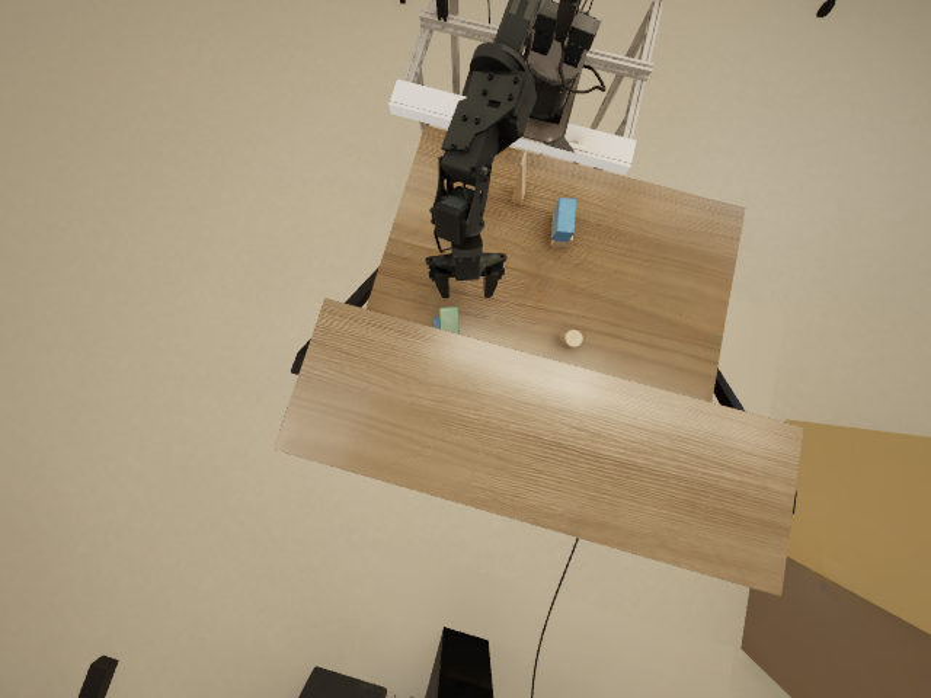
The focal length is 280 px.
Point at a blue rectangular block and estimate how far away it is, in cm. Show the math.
Pixel: (566, 233)
Edge pixels: (562, 241), (566, 198)
Apparent size = √((566 − 562)² + (241 − 198)²) = 43 px
Physical size ≈ 6.8 cm
Distance = focal length × physical size ÷ apparent size = 280 × 6.8 ÷ 43 = 44.3 cm
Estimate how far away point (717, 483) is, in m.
0.336
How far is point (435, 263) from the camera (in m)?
0.342
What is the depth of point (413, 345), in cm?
35.4
